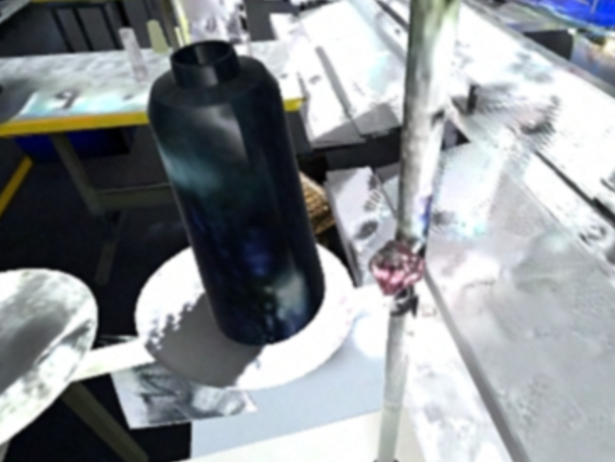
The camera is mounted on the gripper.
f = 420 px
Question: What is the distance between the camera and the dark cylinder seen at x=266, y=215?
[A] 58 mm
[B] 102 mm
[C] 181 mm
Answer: C

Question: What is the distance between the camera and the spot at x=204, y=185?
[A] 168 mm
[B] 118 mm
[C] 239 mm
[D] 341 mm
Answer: A

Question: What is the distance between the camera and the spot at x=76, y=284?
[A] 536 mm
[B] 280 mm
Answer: B

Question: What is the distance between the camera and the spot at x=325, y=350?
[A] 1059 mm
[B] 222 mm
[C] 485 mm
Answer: B

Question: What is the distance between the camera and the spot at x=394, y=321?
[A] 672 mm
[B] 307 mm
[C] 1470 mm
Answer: B

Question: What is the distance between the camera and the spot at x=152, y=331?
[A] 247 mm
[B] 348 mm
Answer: A

